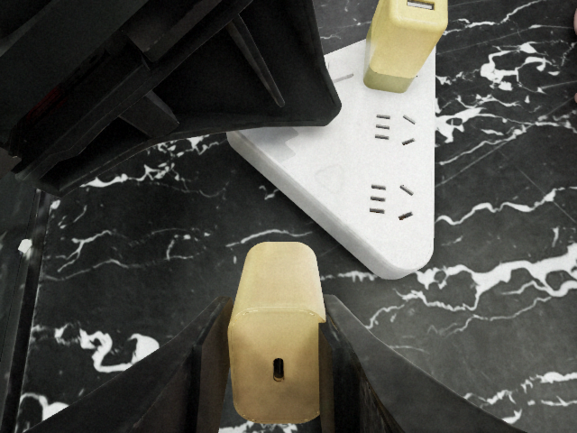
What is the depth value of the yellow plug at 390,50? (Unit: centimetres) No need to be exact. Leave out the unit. 16
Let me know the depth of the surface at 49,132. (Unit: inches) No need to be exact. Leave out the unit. 4
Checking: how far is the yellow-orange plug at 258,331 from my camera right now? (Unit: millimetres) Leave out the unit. 90
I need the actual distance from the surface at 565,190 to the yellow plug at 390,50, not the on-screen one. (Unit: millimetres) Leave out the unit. 130
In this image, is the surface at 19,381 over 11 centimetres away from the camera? Yep
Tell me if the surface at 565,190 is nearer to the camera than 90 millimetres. Nope
